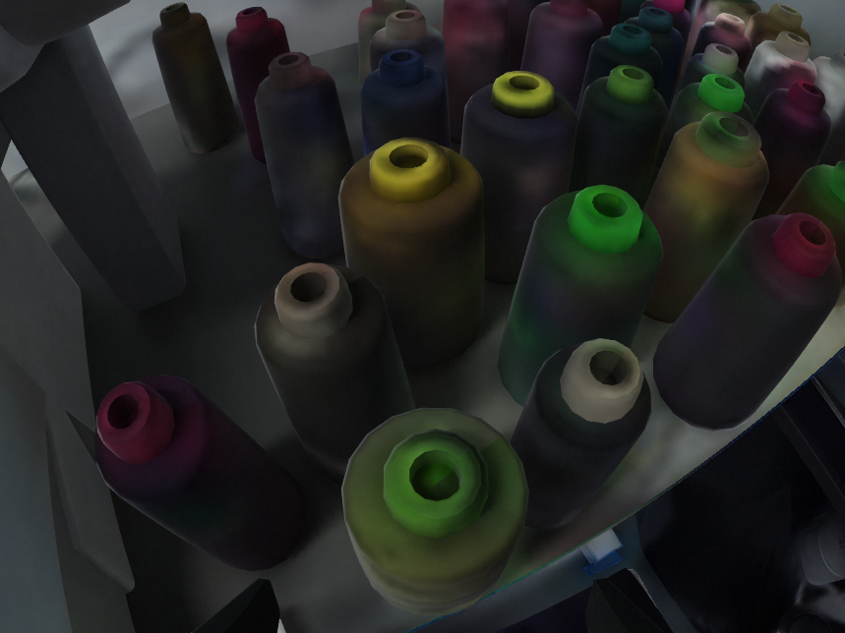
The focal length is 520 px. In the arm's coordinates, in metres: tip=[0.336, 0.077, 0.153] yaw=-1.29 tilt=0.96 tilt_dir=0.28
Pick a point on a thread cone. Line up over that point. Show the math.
Thread cone: pixel (471, 487)
Spot straight below the gripper: (438, 617)
Offset right in the image ≈ 0.011 m
Offset up in the image ≈ 0.029 m
Image right, in the arm's axes = (cos(yaw), sin(yaw)) = (cos(-1.29), sin(-1.29)) = (0.277, -0.961)
Image up, in the arm's axes = (-sin(yaw), cos(yaw)) = (0.961, 0.277)
Move = offset right × image right + offset up × image up = 0.011 × (0.277, -0.961) + 0.029 × (0.961, 0.277) = (0.031, -0.003) m
Target = tip + move = (0.336, 0.077) + (0.031, -0.003) = (0.367, 0.074) m
Distance to move = √(0.031² + (-0.003)²) = 0.031 m
Lined up before the move (within 0.02 m)? 0.031 ≥ 0.02, so no
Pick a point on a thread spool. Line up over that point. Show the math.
Thread spool: pixel (304, 128)
Spot straight below the gripper: (438, 617)
Offset right in the image ≈ -0.073 m
Offset up in the image ≈ 0.223 m
Image right, in the arm's axes = (cos(yaw), sin(yaw)) = (cos(-1.29), sin(-1.29)) = (0.277, -0.961)
Image up, in the arm's axes = (-sin(yaw), cos(yaw)) = (0.961, 0.277)
Move = offset right × image right + offset up × image up = -0.073 × (0.277, -0.961) + 0.223 × (0.961, 0.277) = (0.194, 0.132) m
Target = tip + move = (0.336, 0.077) + (0.194, 0.132) = (0.530, 0.209) m
Distance to move = √(0.194² + 0.132²) = 0.235 m
Lined up before the move (within 0.02 m)? 0.235 ≥ 0.02, so no
